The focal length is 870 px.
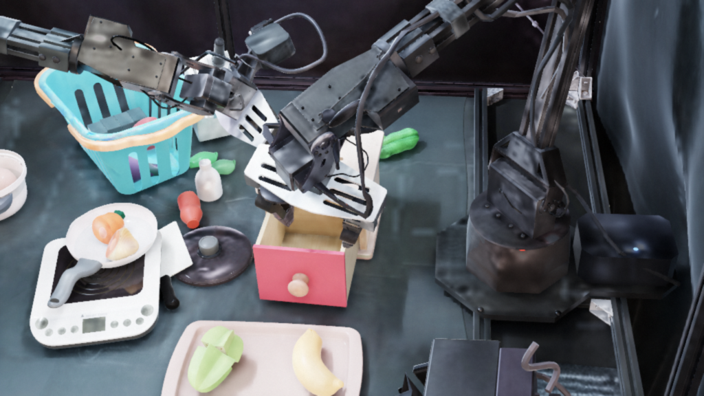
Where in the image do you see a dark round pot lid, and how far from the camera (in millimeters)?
(222, 245), 1170 millimeters

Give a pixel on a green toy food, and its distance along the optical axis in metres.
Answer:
(210, 368), 0.980 metres

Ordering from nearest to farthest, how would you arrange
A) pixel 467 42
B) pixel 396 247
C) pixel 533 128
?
pixel 533 128 < pixel 396 247 < pixel 467 42

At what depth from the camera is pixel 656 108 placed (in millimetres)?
1075

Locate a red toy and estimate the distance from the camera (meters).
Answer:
[194,212], 1.208 meters

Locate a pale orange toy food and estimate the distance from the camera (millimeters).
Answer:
(120, 249), 1083 millimeters

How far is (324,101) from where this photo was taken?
0.794 metres

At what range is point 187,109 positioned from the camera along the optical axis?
1.027 m

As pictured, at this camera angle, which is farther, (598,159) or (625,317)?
(598,159)

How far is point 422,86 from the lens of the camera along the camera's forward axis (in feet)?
4.793

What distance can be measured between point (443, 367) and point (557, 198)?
530 mm

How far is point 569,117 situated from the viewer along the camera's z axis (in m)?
1.410

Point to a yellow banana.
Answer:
(315, 372)

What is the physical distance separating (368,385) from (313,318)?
0.409ft

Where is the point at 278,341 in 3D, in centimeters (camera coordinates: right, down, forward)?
(-8.9, 17.3, 104.6)

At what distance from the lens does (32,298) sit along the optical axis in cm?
111.9

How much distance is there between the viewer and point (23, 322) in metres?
1.087

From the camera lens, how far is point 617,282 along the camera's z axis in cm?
106.9

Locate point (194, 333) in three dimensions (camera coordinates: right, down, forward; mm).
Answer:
(-190, 164, 1049)

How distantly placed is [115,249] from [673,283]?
690mm

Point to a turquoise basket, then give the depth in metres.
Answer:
(53, 93), 1.264 metres

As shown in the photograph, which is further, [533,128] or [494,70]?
[494,70]

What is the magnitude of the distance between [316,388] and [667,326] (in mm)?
510
